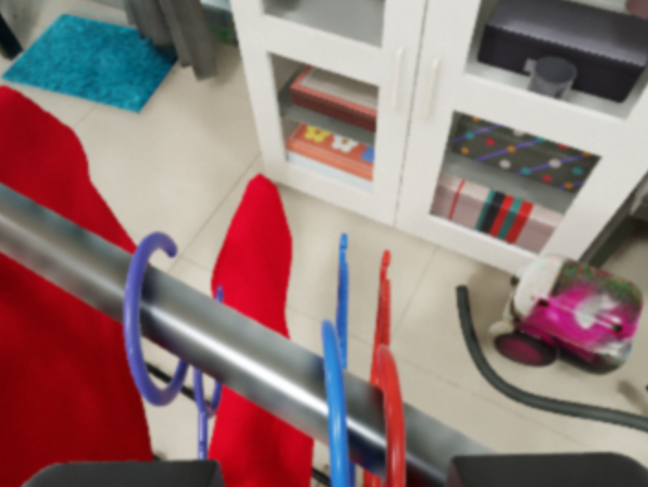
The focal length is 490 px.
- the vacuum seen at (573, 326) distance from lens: 95 centimeters
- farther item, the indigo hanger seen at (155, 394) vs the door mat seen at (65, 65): the door mat
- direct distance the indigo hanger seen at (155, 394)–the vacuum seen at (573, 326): 96 centimeters
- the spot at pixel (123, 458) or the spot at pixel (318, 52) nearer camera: the spot at pixel (123, 458)
